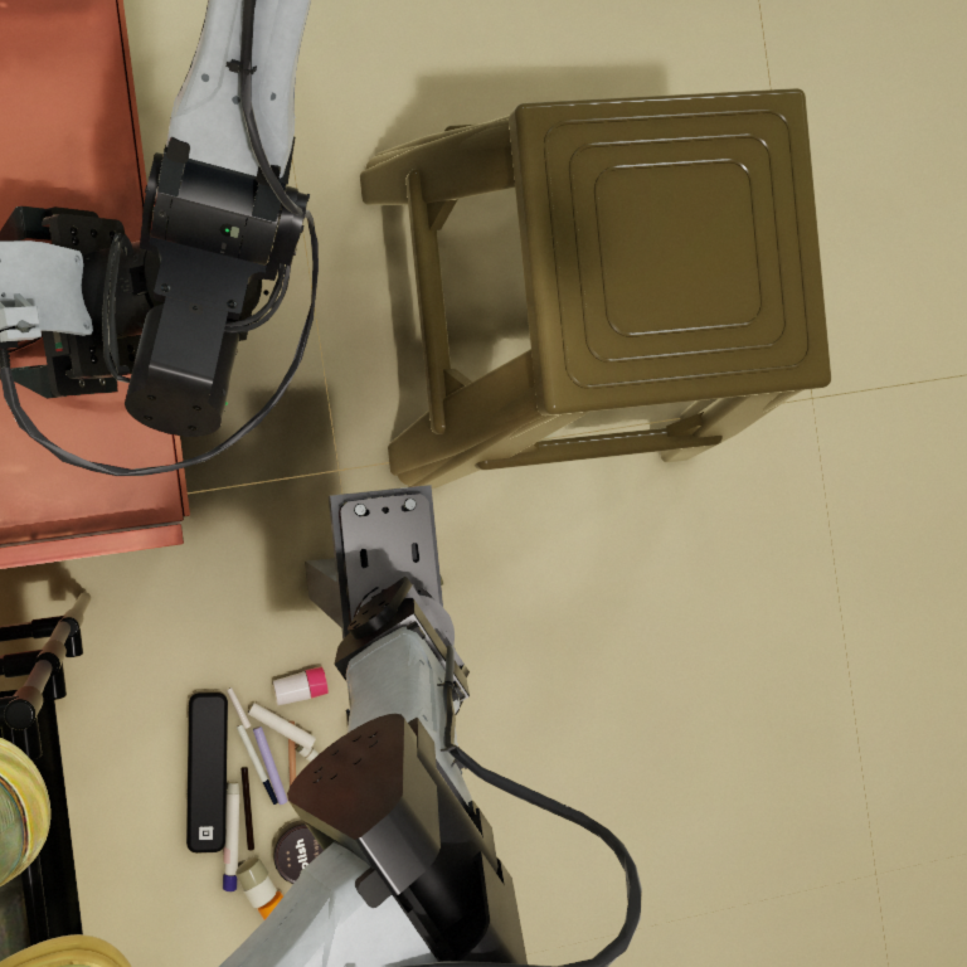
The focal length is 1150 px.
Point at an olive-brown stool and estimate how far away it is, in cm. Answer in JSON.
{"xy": [701, 290], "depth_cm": 97.8}
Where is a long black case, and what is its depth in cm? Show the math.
Pixel: (209, 772)
Edge pixels: (205, 852), (208, 691)
Span in pixels = sqrt((208 - 205)**2 + (852 - 691)**2) = 161 px
Actual span ~ 17.9 cm
Depth = focal length * actual span / span in pixels = 1150 * 17.9 / 161 = 127.9 cm
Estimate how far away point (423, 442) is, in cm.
122.4
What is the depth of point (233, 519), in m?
1.301
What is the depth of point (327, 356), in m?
1.317
